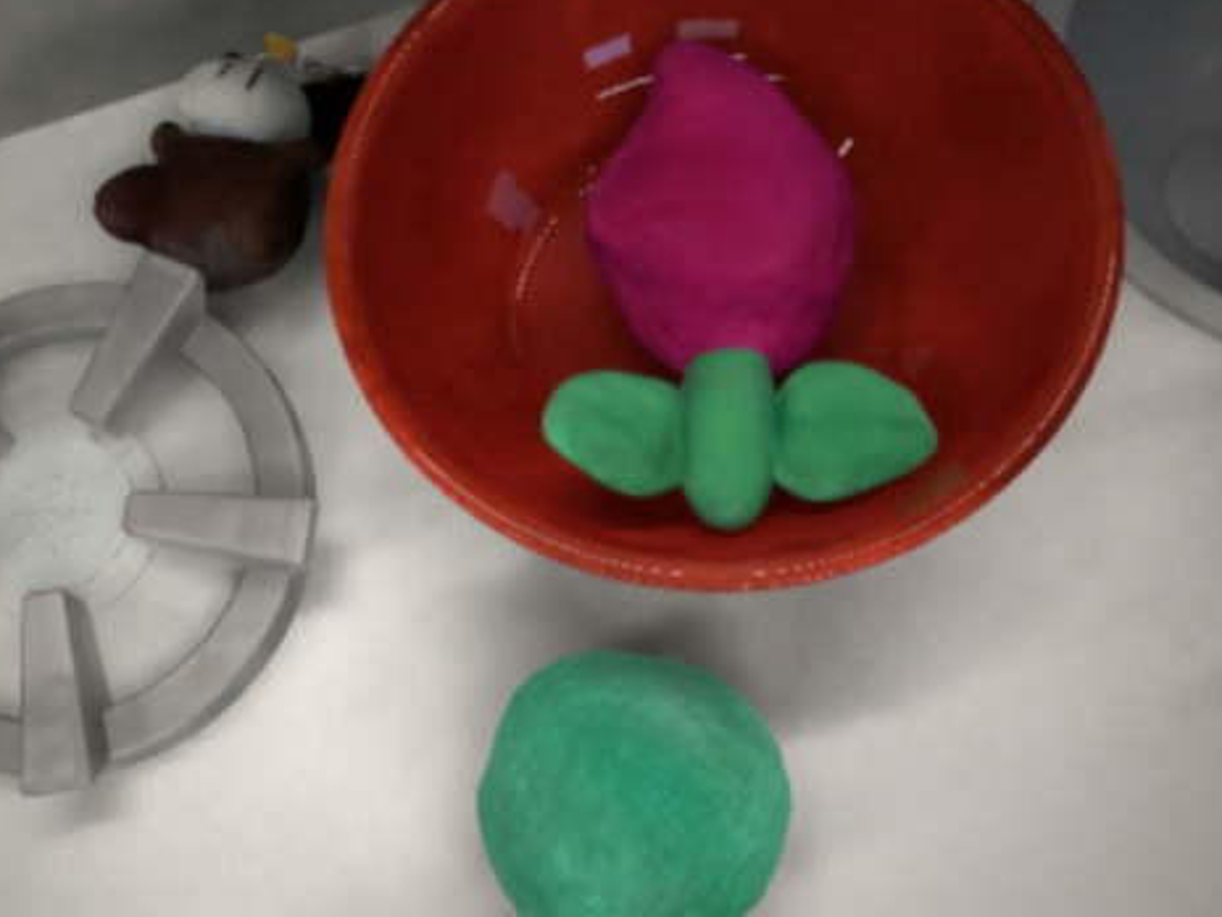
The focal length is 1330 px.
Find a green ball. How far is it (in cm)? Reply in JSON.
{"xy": [628, 805], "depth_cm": 25.5}
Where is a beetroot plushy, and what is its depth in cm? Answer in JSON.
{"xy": [743, 185], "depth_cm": 28.0}
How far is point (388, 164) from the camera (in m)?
0.298
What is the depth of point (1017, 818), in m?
0.301
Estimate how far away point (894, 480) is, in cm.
27.7
